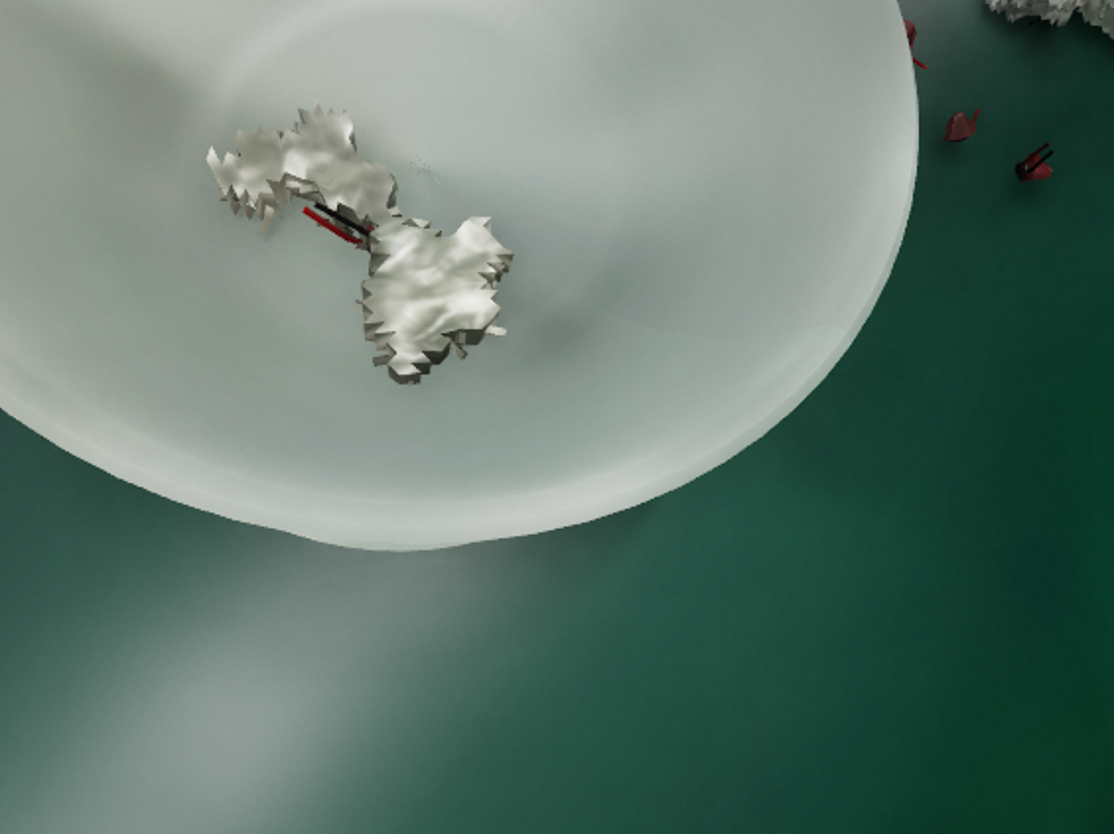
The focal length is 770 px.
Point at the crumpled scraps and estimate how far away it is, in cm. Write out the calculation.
Position in the image: (420, 267)
Opposite edges: (433, 228), (433, 364)
Size in pixels = 364 - 228 = 136 px
Actual size ≈ 1.5 cm
Depth = focal length × actual size / size in pixels = 770 × 1.5 / 136 = 8.5 cm
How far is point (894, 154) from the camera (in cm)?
6.8
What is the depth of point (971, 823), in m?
0.117
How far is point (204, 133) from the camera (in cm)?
8.4
